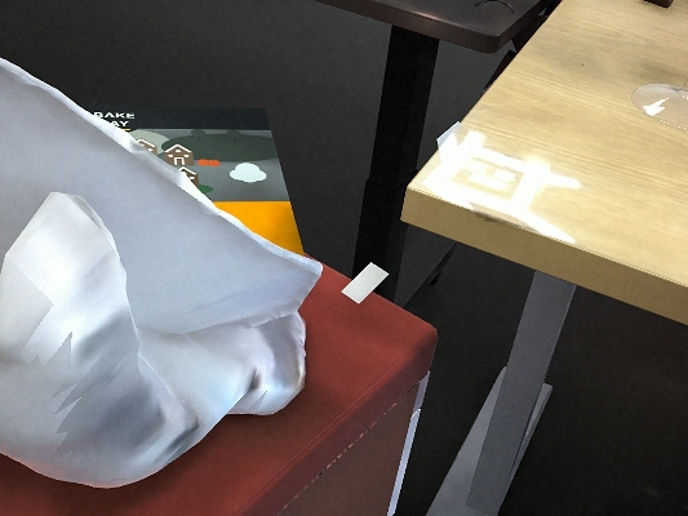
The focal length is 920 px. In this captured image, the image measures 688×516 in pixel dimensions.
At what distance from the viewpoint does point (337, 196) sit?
1948mm

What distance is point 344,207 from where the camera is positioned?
1.92 meters

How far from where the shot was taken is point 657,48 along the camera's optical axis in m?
0.84

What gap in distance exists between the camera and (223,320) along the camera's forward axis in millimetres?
619

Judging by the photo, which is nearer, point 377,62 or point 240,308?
point 240,308

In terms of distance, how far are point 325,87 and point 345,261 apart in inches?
28.79

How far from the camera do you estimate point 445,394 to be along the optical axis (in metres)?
1.51

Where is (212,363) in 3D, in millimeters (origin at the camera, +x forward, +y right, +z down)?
(605, -87, 69)

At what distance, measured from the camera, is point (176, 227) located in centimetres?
50.1

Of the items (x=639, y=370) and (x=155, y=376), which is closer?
(x=155, y=376)

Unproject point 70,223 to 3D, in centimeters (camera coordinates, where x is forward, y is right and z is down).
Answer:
(41.6, -12.4, -1.5)

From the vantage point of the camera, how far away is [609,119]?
71.4cm

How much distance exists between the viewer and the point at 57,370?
1.395 ft

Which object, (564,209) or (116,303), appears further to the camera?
(564,209)

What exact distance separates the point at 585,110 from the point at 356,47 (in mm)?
1917

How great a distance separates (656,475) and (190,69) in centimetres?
150.0

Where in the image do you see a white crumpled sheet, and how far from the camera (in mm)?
[22,256], 408 mm

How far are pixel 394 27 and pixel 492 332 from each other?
0.68 meters
